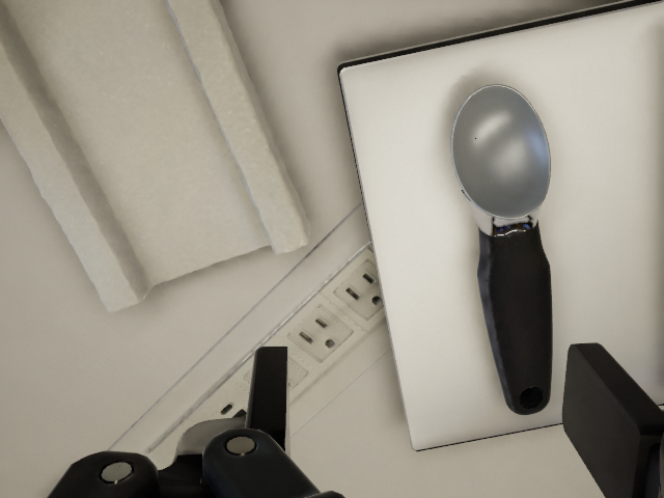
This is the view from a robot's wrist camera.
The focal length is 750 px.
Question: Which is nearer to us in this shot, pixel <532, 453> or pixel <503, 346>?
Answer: Pixel <503, 346>.

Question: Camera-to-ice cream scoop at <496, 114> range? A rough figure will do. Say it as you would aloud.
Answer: Thirty-five centimetres.

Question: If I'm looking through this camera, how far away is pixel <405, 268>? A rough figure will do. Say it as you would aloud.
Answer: Thirty-nine centimetres.

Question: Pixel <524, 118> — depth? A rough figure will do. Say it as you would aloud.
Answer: Thirty-five centimetres.

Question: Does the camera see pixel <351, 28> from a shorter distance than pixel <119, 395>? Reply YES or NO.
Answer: YES.

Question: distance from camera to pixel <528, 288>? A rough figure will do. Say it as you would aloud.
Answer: Thirty-seven centimetres.

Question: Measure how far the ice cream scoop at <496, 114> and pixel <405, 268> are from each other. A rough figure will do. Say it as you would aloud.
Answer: Nine centimetres.

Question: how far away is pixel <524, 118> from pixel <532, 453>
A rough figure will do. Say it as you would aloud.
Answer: Twenty-three centimetres.

